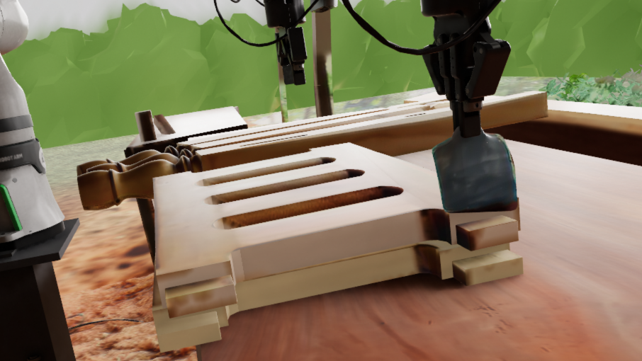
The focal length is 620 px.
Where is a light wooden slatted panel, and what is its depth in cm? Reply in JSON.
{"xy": [276, 284], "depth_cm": 66.6}
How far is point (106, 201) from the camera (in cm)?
125.1
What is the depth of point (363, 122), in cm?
143.0
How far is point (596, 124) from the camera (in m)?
1.345
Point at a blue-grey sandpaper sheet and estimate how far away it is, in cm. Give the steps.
Location: (492, 180)
Opposite edges: (436, 171), (514, 166)
Span in the image = sqrt((514 - 436)^2 + (171 - 166)^2) = 78 px
True span: about 8.8 cm
Distance = focal length * true span / span in the image = 620 * 8.8 / 78 = 69.9 cm
